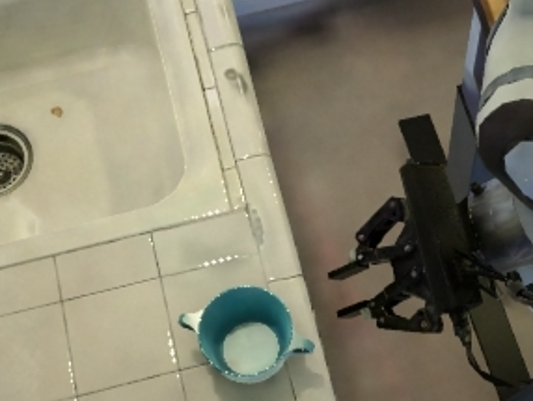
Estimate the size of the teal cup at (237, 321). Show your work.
Real size ≈ 10.2 cm
Edge pixels: (217, 294), (275, 372)
Size in the image = √((275 - 217)² + (372 - 294)²) = 97 px
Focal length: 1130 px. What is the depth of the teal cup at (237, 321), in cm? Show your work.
Distance = focal length × real size / size in the image = 1130 × 10.2 / 97 = 118.8 cm
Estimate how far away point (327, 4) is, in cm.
249.2
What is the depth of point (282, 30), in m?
2.468
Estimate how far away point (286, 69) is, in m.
2.429
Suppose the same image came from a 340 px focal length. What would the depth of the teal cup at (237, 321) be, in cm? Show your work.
Distance = focal length × real size / size in the image = 340 × 10.2 / 97 = 35.8 cm
